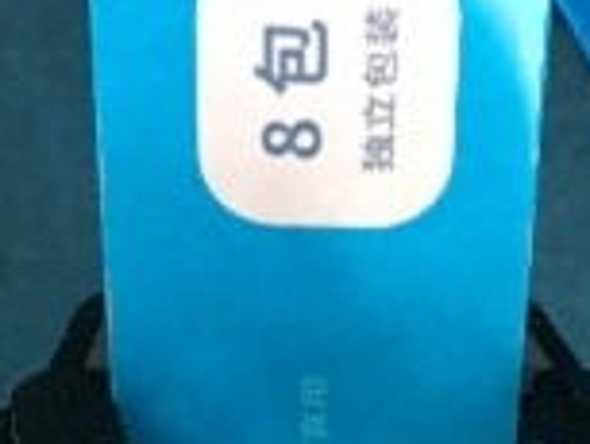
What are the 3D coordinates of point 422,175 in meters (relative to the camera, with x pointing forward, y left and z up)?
(0.103, -0.015, 0.006)

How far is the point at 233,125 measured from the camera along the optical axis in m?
0.101

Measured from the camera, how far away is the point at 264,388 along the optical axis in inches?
4.47

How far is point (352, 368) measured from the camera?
112 mm

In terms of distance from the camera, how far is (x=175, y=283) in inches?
4.28

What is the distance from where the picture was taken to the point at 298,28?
9.7cm

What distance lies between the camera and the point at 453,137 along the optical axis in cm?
10.1

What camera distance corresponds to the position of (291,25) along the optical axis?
97 millimetres

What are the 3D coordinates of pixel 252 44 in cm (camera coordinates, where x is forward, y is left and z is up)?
(9.8, 0.5, 2.1)

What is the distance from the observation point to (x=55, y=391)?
0.347 ft

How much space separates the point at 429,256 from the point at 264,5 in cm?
3.7

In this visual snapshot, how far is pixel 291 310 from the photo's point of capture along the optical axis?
110 millimetres

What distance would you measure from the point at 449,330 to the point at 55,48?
0.272m

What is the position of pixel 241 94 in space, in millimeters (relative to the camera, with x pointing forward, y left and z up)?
(100, 7, 15)
